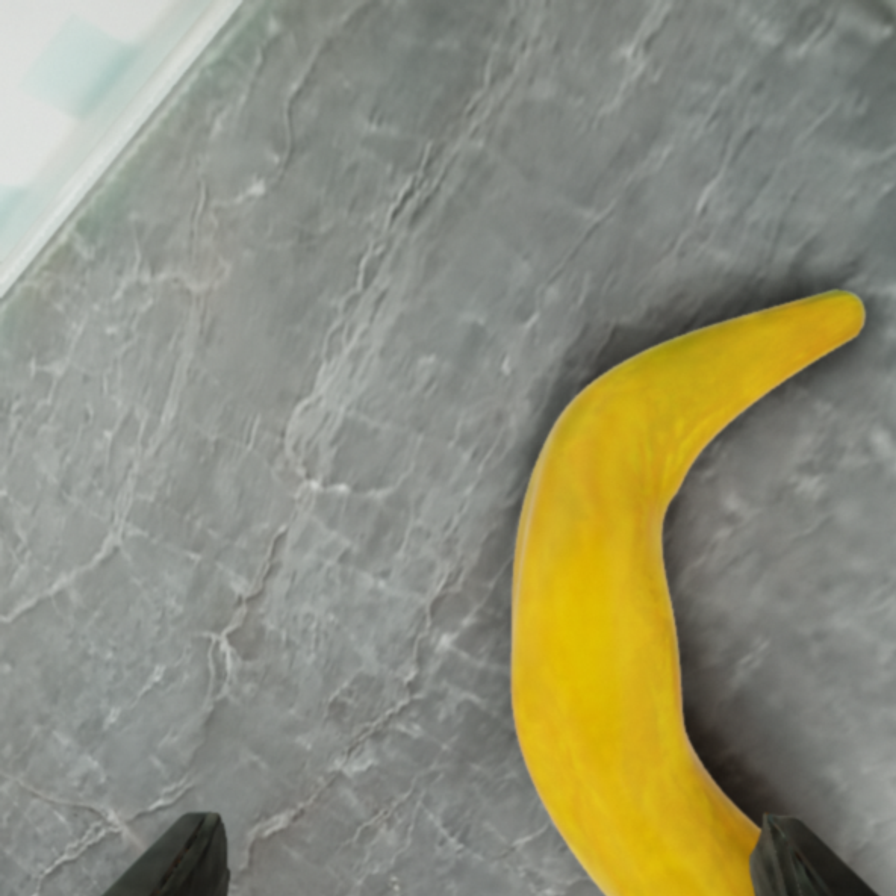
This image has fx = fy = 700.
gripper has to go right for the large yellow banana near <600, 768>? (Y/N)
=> Y
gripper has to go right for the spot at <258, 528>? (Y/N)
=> N
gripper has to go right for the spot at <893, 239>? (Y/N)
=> Y
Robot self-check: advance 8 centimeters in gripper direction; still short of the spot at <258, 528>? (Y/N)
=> Y
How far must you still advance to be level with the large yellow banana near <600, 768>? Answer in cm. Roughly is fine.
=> 3 centimeters
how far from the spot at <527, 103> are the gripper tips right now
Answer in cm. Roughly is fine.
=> 15 centimeters
